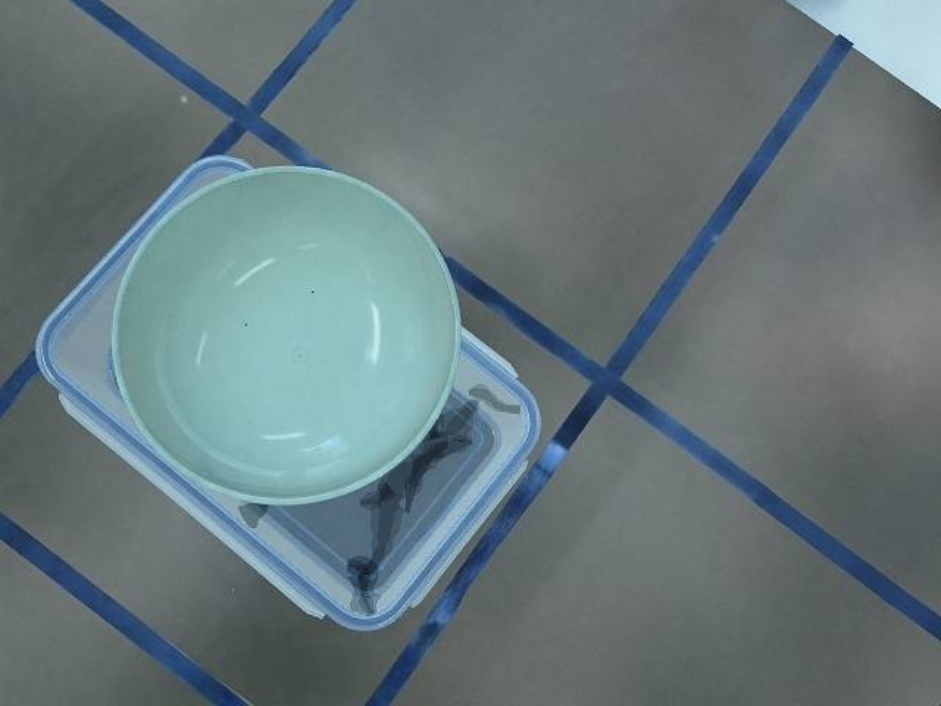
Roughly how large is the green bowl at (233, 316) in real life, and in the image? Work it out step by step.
True size ≈ 13.5 cm
Edge pixels: (111, 336), (461, 336)
Apparent size = 461 − 111 = 350 px
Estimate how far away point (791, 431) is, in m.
0.555
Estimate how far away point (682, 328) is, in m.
0.561
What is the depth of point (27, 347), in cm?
53.6
